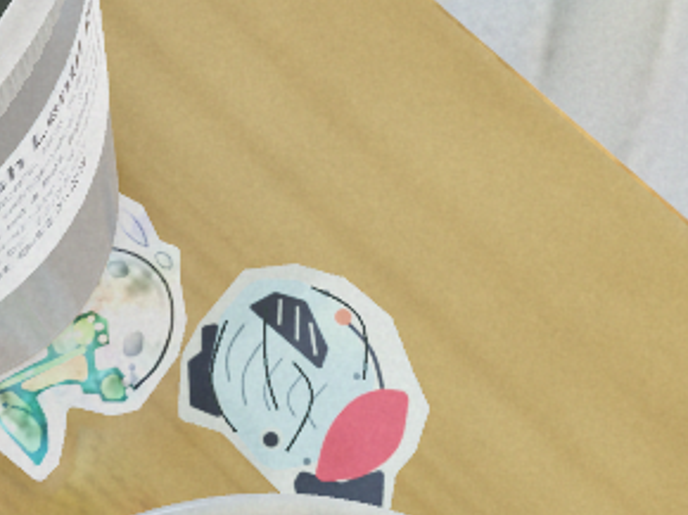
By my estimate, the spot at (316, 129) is 0.285 metres from the camera.
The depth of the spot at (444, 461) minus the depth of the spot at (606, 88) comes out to -0.665 metres.
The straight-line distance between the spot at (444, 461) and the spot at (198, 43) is 0.114 metres.
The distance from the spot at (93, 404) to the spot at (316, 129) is 0.082 metres.
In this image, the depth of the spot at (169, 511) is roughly 0.136 metres.
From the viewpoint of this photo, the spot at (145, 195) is 0.279 metres away.
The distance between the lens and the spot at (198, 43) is 0.290 metres.
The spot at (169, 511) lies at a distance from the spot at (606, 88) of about 0.836 metres.
